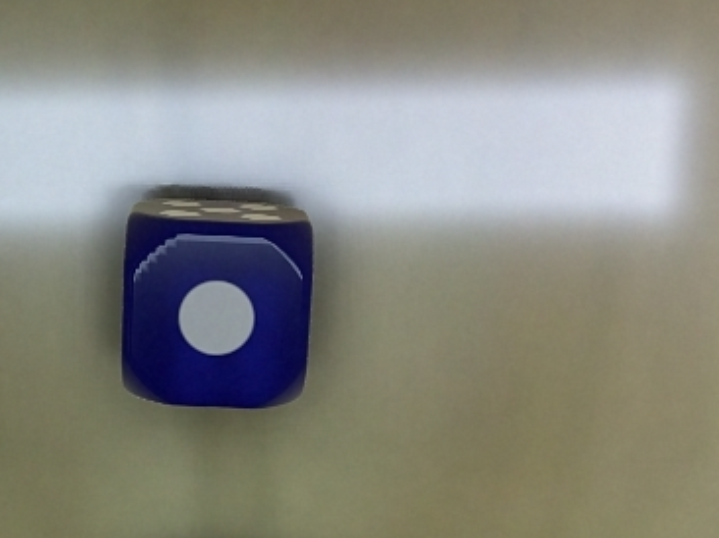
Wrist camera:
Teleop here, how wide is the blue die located at (252, 322) so I can set the jaws (centimeters)?
Answer: 1.2
